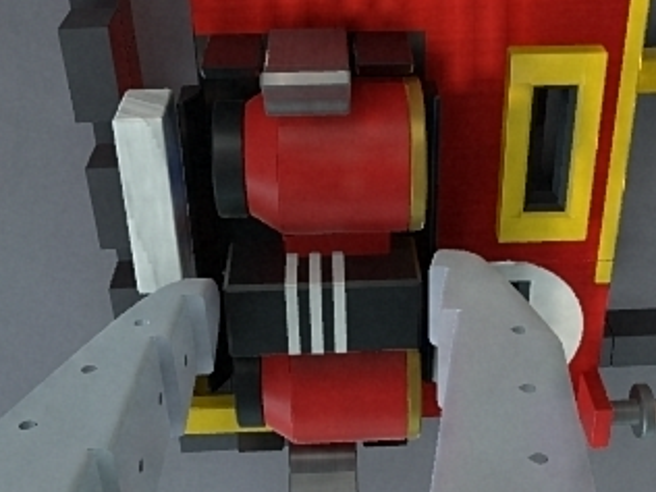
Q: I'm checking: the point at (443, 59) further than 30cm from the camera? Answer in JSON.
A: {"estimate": false}
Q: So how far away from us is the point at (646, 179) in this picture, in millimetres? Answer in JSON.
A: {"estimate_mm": 190}
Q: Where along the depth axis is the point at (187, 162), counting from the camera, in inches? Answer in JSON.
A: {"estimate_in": 5.3}
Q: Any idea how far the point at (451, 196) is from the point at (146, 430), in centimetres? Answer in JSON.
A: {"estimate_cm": 5.9}
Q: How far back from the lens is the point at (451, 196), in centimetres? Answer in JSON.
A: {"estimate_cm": 14.3}
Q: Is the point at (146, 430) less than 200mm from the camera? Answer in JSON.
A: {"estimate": true}
